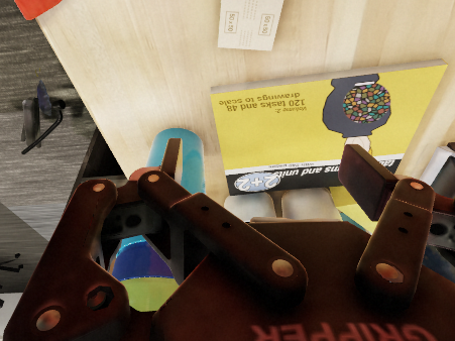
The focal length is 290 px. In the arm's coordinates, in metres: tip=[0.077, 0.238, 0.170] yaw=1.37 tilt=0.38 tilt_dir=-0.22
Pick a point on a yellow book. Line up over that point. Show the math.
Yellow book: pixel (286, 145)
Going straight down, the gripper lands at: (242, 38)
Gap right in the image ≈ 0.071 m
Gap up in the image ≈ -0.138 m
Image right, in the arm's axes = (cos(yaw), sin(yaw)) = (cos(1.37), sin(1.37)) = (0.199, 0.980)
Image up, in the arm's axes = (-sin(yaw), cos(yaw)) = (-0.980, 0.199)
Move = gap right × image right + gap up × image up = 0.071 × (0.199, 0.980) + (-0.138) × (-0.980, 0.199) = (0.149, 0.042) m
New position = tip + move = (0.077, 0.238) + (0.149, 0.042) = (0.226, 0.280) m
Length of the move = √(0.149² + 0.042²) = 0.155 m
Already lined up (within 0.02 m)? 0.155 ≥ 0.02, so no
